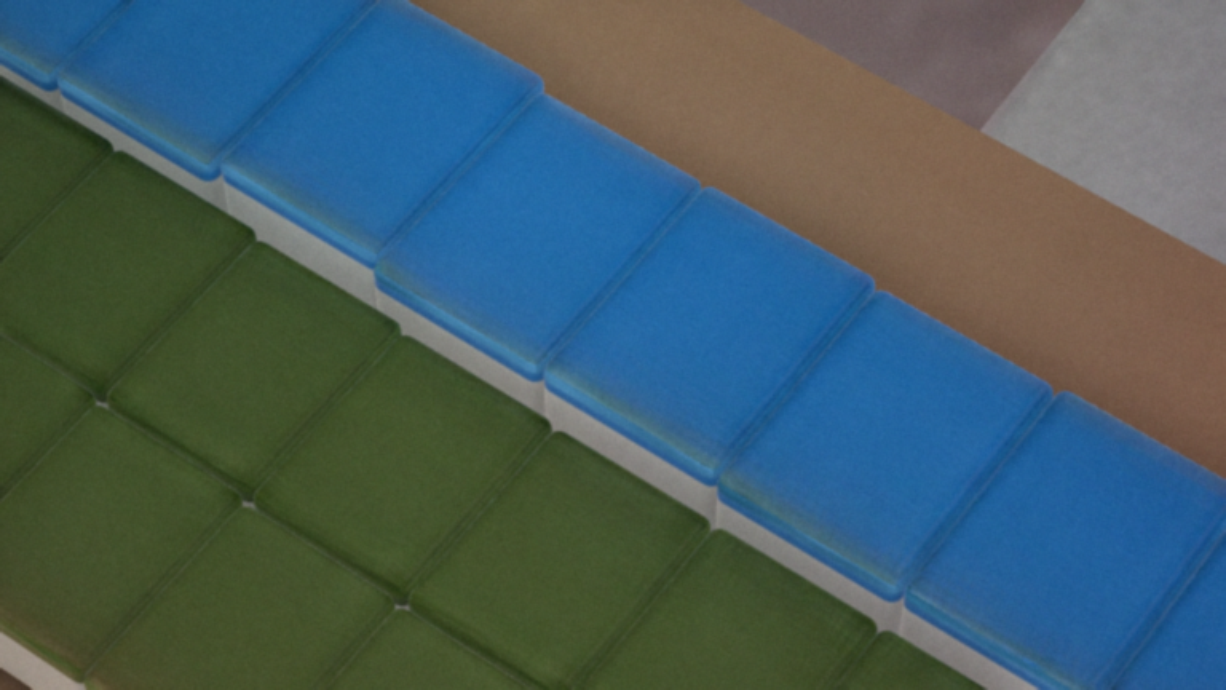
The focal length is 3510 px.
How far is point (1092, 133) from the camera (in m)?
1.050
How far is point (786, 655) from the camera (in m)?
0.488
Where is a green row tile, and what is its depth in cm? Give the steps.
Pixel: (575, 555)
Edge pixels: (486, 505), (632, 625)
Span in the image = sqrt((632 - 486)^2 + (625 - 505)^2) = 189 px
Actual span ≈ 2.8 cm
Depth = focal length * actual span / span in the image = 3510 * 2.8 / 189 = 52.0 cm
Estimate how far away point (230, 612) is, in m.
0.493
